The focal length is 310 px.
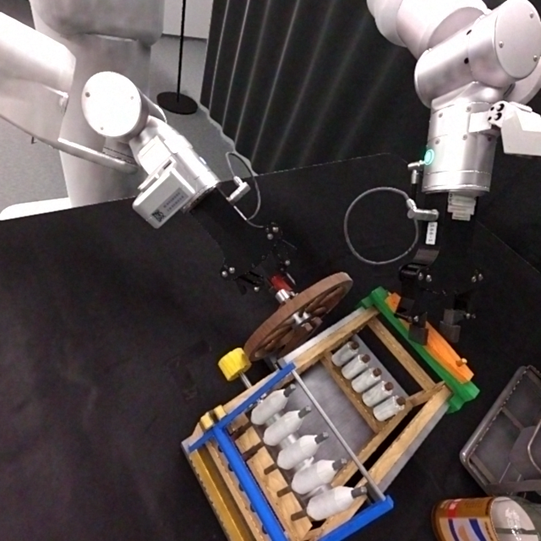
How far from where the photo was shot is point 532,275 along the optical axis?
69.8 centimetres

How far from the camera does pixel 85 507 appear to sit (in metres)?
0.258

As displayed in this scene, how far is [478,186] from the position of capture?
27.4 centimetres

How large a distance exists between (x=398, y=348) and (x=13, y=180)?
5.542 ft

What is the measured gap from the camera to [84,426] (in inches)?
11.46

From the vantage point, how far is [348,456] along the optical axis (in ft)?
1.076

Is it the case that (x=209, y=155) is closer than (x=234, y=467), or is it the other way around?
(x=234, y=467)

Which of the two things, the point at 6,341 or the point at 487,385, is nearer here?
the point at 6,341

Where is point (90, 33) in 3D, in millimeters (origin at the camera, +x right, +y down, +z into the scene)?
(-264, -348, 452)

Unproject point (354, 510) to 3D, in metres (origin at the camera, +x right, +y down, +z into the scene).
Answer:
(0.062, 0.178, 0.229)

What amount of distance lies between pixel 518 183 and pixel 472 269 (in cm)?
74.0

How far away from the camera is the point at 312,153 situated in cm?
143.4

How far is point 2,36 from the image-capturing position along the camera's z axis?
249 millimetres

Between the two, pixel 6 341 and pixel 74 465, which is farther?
pixel 6 341

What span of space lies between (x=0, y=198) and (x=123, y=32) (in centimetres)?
121.0

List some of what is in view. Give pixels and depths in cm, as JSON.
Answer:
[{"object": "grey utensil holder", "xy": [520, 485], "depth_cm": 31.7}, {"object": "green wooden beam", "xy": [467, 393], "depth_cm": 30.3}, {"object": "wheel", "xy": [253, 350], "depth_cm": 28.5}, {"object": "orange wooden bar", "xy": [443, 357], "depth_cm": 30.8}, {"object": "yellow cylinder", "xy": [239, 363], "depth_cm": 30.4}, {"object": "spindle", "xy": [265, 414], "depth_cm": 22.8}]

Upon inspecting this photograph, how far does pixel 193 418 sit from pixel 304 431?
0.391ft

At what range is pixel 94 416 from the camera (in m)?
0.298
